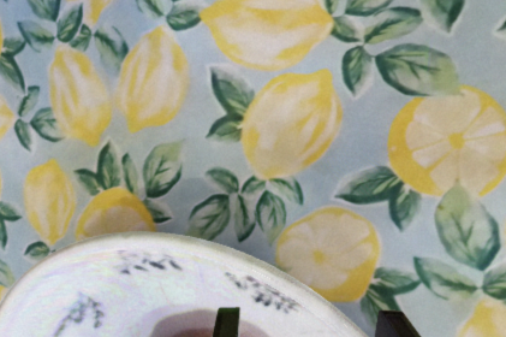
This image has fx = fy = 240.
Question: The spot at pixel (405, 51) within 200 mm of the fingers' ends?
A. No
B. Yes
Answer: B.

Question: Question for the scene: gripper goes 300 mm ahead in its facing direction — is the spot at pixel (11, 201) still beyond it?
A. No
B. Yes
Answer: A.

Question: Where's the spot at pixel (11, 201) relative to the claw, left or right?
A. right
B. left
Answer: B.

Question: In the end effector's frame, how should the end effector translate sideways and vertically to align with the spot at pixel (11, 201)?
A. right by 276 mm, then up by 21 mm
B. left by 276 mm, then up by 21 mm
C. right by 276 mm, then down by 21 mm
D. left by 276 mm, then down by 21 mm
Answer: D.

